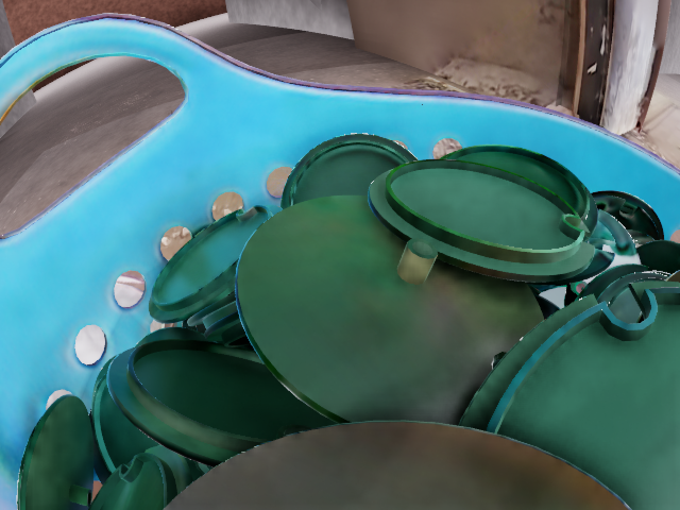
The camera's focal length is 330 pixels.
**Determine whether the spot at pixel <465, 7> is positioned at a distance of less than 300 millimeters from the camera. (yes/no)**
No.

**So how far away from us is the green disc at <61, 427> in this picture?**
72 millimeters.

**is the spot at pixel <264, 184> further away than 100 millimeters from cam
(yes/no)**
Yes.

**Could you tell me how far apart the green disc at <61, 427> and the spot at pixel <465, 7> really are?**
Best guess: 1121 millimeters.

